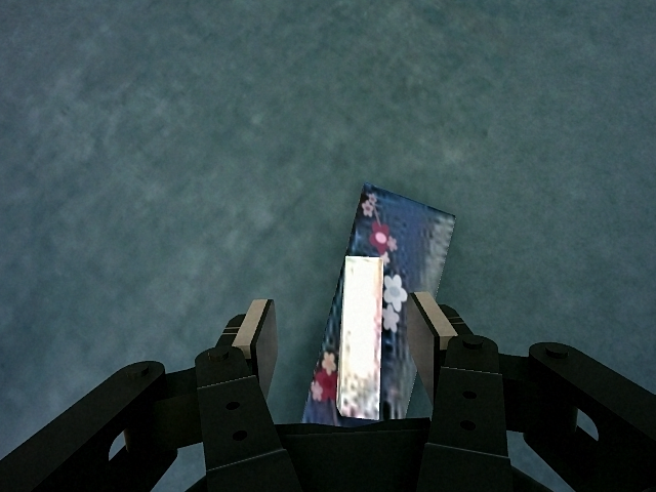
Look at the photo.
How far into the scene is the surface at 350,297, counting from the camera?
(a) 16.9 in (b) 60.7 in (c) 32.0 in (d) 8.9 in
(d)
Depth to the surface at 241,445, please.
(a) 1.8 in (b) 2.8 in (c) 4.3 in (d) 1.2 in
(b)
Quick one: depth of the surface at 174,397?
(a) 2.7 in (b) 4.1 in
(b)
